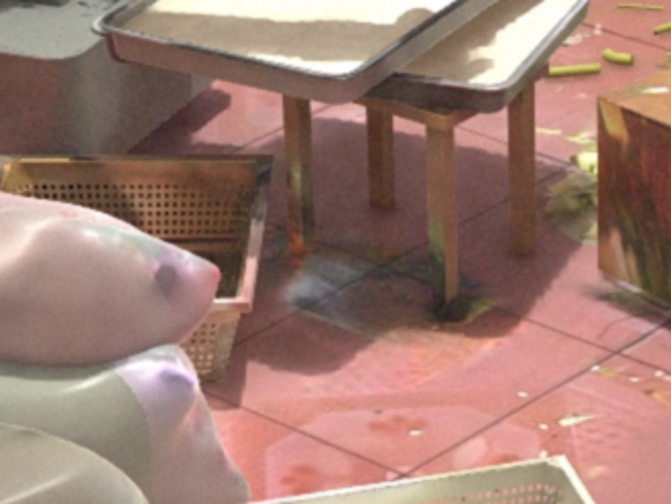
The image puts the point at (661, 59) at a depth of 5.68 m.
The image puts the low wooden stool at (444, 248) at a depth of 4.95 m.
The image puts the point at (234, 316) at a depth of 4.75 m.
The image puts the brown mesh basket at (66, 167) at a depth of 5.14 m.
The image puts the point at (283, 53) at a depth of 4.85 m.
